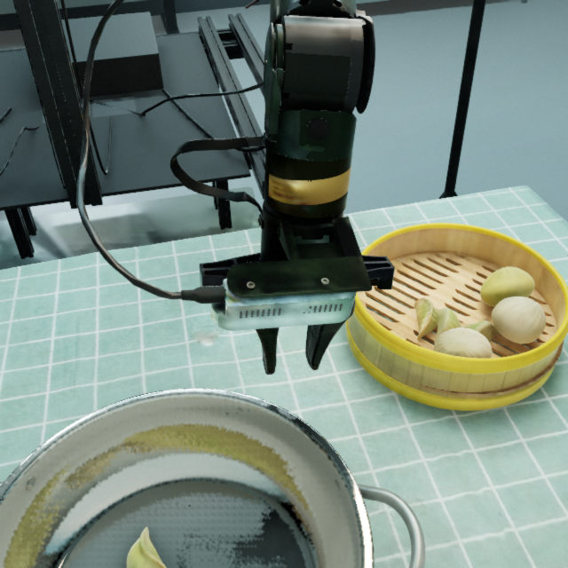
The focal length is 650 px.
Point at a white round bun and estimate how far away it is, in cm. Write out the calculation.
Position in the image: (517, 318)
Edges: (501, 300), (537, 337)
Size in the image = sqrt((537 - 501)^2 + (337 - 300)^2) = 52 px
True size: about 4.8 cm
Depth = focal length * true size / size in the image = 650 * 4.8 / 52 = 60.0 cm
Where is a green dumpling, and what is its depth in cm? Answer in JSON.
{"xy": [429, 312], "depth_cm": 64.6}
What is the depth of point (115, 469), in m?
0.55
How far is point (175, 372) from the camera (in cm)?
65.1
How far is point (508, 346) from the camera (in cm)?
64.1
